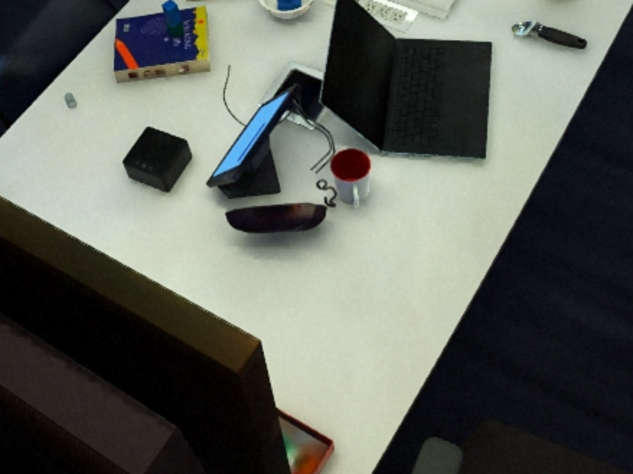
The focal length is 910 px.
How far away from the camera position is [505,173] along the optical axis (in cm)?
207.2

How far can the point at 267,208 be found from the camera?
6.237ft

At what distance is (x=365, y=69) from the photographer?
213.6cm

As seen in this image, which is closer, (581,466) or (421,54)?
(581,466)

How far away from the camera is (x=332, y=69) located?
2.035 metres

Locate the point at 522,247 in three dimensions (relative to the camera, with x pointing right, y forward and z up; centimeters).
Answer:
(61.9, 282.5, -3.0)

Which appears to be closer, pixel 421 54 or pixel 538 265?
pixel 421 54

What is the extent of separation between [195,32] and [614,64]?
1.556 meters

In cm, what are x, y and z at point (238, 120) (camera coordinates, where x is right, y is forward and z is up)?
(-18.8, 219.2, 28.3)

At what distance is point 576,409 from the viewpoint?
2.567m

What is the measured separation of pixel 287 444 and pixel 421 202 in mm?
624

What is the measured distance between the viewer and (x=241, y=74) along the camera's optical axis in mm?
2269

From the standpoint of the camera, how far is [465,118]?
2.136 metres

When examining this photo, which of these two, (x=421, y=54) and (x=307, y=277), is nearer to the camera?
(x=307, y=277)

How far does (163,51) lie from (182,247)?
21.74 inches

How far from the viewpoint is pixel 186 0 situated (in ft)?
7.882

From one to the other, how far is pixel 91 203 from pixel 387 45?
2.659ft
